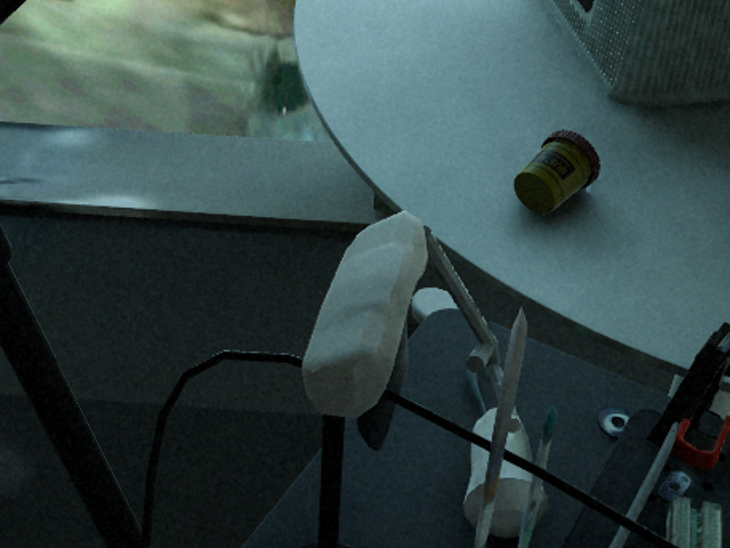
distance from camera to the small yellow container at 563,150 - 897 mm.
range to the spot at 403,74 - 1045 mm.
the spot at 337,313 depth from viewpoint - 494 mm.
the spot at 599,446 range from camera - 740 mm.
range to the spot at 395,272 - 497 mm.
